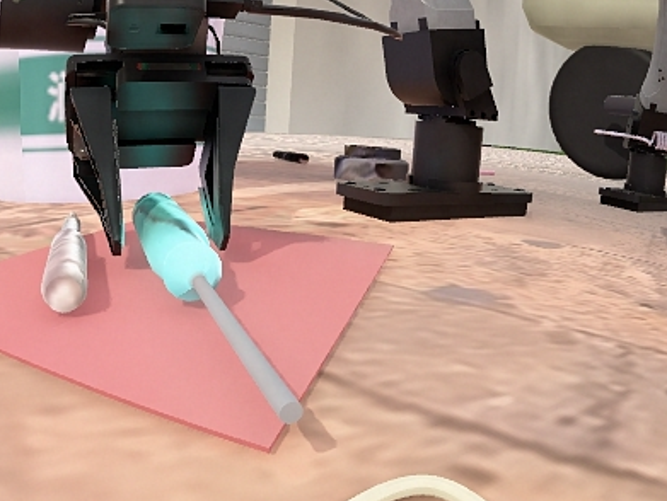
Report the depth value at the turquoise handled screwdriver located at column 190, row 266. approx. 19 cm
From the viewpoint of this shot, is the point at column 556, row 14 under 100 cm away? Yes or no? no
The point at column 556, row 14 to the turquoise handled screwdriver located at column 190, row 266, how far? approx. 146 cm
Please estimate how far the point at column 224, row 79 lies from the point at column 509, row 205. approx. 33 cm
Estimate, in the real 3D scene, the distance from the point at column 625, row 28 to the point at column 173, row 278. approx. 141 cm
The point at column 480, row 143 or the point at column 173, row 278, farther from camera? the point at column 480, row 143
